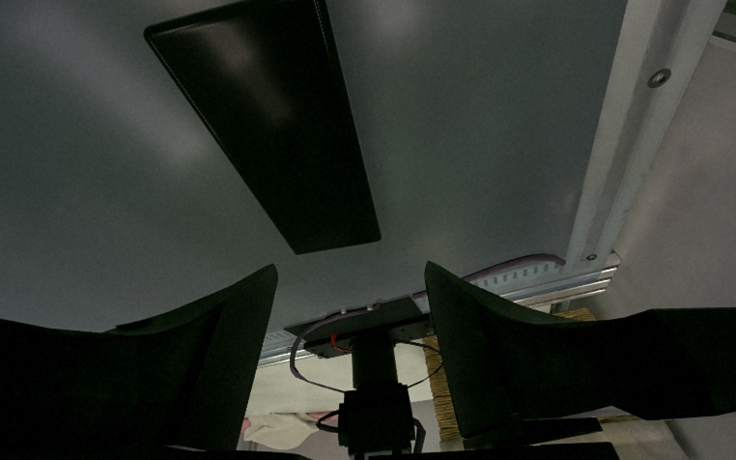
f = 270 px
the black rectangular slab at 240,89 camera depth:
12.2 cm
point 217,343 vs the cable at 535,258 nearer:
Point 217,343
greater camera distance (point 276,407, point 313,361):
Point 276,407
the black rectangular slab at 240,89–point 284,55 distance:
2.6 cm
